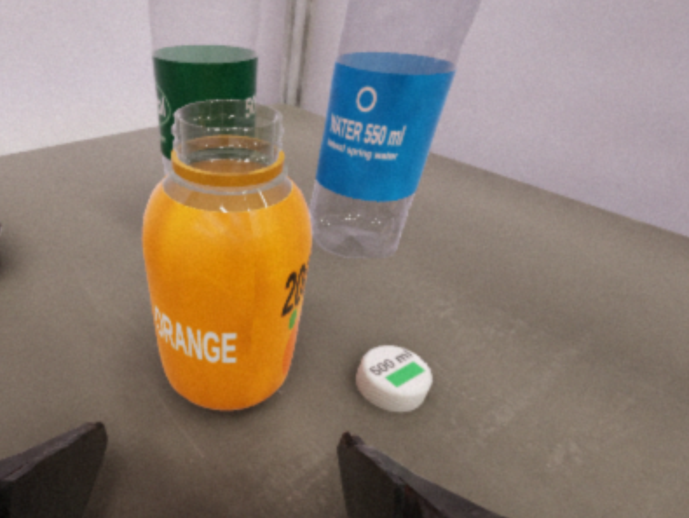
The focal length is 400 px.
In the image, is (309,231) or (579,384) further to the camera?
(579,384)

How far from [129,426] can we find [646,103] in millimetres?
486

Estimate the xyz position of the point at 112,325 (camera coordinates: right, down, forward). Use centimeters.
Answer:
(-13.0, 3.5, 19.0)

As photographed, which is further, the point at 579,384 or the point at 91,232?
the point at 91,232

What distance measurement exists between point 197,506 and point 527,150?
489 mm

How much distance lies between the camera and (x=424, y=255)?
0.314 meters

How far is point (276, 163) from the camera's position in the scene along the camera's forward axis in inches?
5.08

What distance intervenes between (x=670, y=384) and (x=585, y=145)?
0.296 meters

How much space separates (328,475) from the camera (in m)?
0.149

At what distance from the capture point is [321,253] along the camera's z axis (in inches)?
11.53

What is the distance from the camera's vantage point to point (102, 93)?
17.86 inches

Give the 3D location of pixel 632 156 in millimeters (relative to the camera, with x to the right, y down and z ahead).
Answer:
(230, -75, 468)

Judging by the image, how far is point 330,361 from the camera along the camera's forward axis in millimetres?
204

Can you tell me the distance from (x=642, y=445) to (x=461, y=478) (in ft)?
0.285

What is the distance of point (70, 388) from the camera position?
0.150 metres

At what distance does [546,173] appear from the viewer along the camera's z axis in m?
0.511
